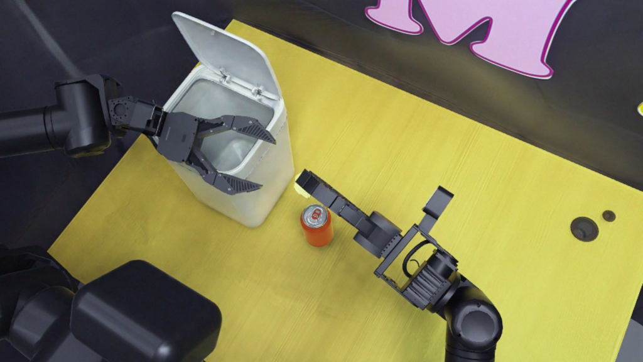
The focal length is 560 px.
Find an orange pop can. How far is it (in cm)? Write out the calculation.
Pixel: (314, 214)
Edge pixels: (302, 229), (332, 221)
Apparent span = √((332 - 302)² + (229 - 221)²) = 31 px
Real span ≈ 6.4 cm
Distance = focal length · real span / apparent span = 560 · 6.4 / 31 = 115.6 cm
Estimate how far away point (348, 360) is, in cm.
116.5
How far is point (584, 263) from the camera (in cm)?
121.8
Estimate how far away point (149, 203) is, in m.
1.357
